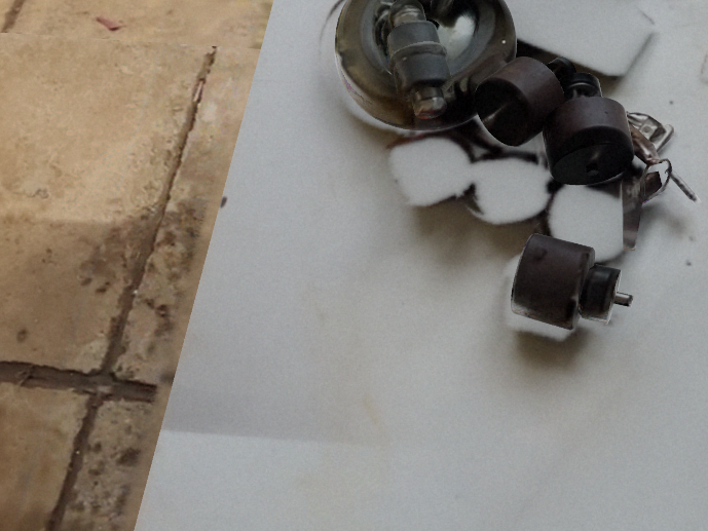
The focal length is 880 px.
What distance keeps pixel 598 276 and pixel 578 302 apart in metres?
0.01

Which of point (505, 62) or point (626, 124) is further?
point (505, 62)

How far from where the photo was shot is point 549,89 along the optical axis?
1.290ft

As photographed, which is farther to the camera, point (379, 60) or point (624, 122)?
point (379, 60)

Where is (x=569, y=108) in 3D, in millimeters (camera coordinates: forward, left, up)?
(386, -95, 70)

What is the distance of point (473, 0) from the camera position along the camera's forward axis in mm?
437

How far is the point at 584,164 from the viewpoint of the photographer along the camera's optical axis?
1.282ft

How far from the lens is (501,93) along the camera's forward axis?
393mm

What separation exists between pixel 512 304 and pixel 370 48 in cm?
15.2

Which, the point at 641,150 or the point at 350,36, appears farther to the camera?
the point at 350,36

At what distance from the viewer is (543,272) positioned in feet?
1.19

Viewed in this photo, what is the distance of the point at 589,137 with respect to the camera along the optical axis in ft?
1.24

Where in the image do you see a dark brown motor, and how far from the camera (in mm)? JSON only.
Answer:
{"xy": [549, 273], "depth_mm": 361}

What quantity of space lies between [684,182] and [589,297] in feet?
0.23

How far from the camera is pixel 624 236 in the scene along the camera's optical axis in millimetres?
392

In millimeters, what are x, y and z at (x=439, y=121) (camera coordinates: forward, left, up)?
(426, -41, 70)

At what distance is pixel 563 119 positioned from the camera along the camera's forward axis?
38.6cm

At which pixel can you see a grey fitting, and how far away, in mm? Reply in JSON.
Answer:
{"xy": [410, 42], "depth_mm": 403}

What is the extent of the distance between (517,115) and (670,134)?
75 millimetres

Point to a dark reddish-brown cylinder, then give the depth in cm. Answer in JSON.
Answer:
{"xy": [520, 103], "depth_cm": 38.9}
